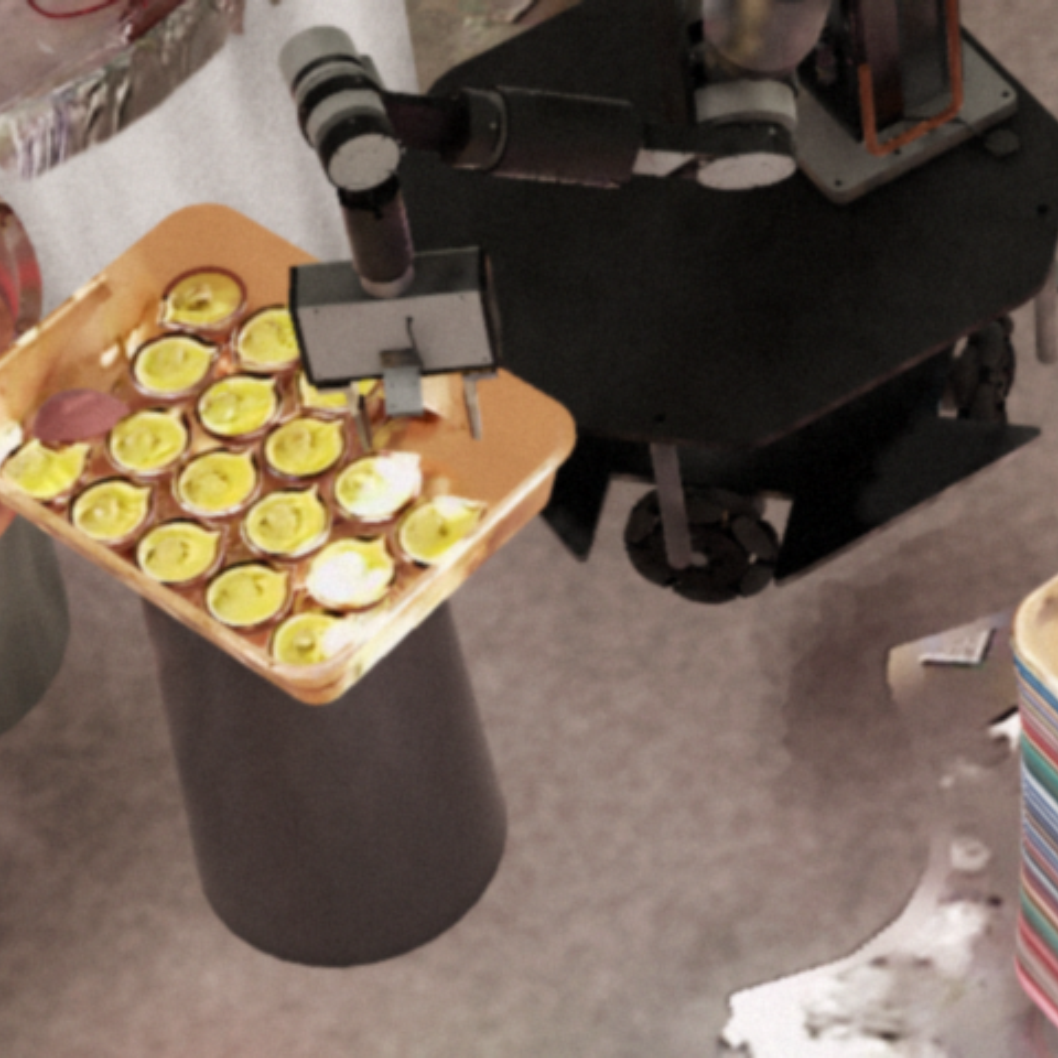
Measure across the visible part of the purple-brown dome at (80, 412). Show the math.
Real size ≈ 7.2 cm
Edges: (35, 420), (125, 405)
Apparent size = √((125 − 35)² + (420 − 405)²) = 91 px
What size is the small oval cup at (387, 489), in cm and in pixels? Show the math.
Real size ≈ 7.0 cm
Edges: (330, 489), (420, 489)
Apparent size = 420 − 330 = 90 px
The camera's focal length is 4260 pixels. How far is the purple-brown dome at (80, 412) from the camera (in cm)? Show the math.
Distance = focal length × real size ÷ apparent size = 4260 × 7.2 ÷ 91 = 337.1 cm
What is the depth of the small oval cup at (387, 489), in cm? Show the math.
Distance = focal length × real size ÷ apparent size = 4260 × 7.0 ÷ 90 = 331.3 cm
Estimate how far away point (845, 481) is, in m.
3.660
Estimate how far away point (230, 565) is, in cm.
321.3
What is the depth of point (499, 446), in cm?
329.5
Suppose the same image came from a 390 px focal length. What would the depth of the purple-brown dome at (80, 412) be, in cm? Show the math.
Distance = focal length × real size ÷ apparent size = 390 × 7.2 ÷ 91 = 30.9 cm
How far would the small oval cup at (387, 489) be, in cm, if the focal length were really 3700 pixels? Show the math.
Distance = focal length × real size ÷ apparent size = 3700 × 7.0 ÷ 90 = 287.8 cm
